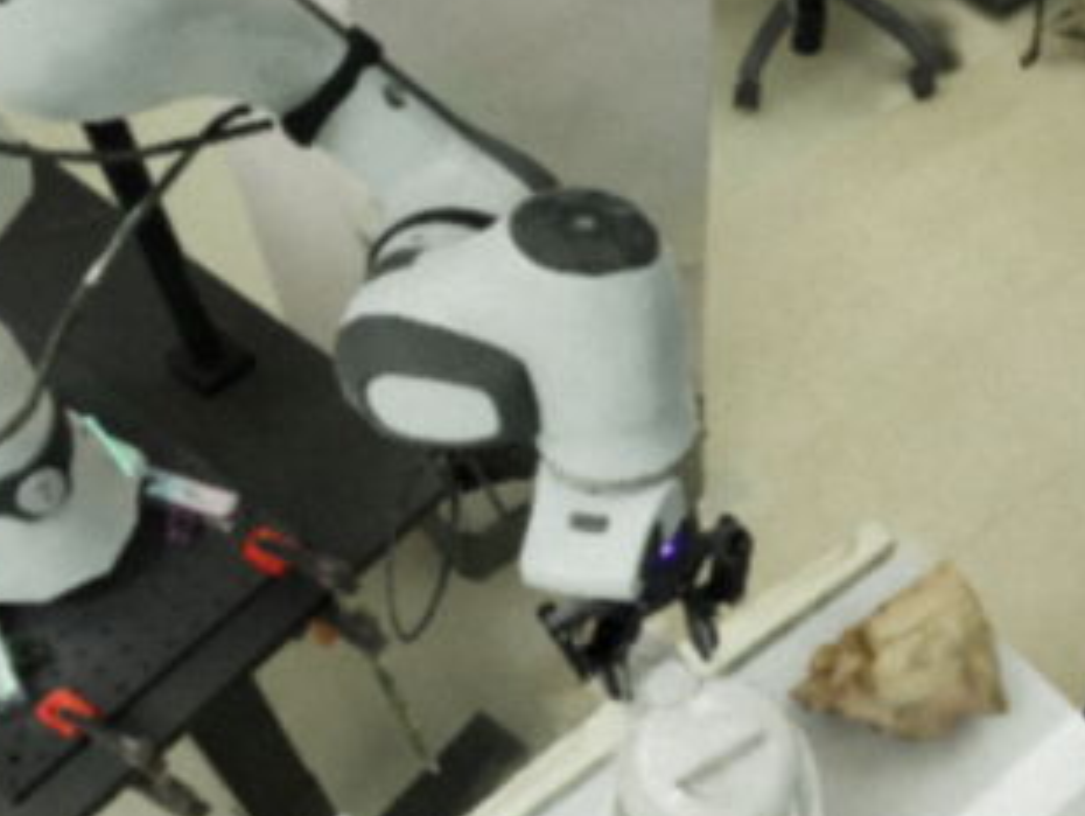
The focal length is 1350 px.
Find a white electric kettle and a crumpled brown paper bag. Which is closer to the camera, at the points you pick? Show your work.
White electric kettle: pixel (691, 758), depth ≈ 82.2 cm
Crumpled brown paper bag: pixel (936, 656), depth ≈ 104.0 cm
Comparison: 82.2 < 104.0
Closer: white electric kettle
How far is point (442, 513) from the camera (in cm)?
202.6
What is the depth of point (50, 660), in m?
1.099
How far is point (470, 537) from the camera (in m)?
2.028
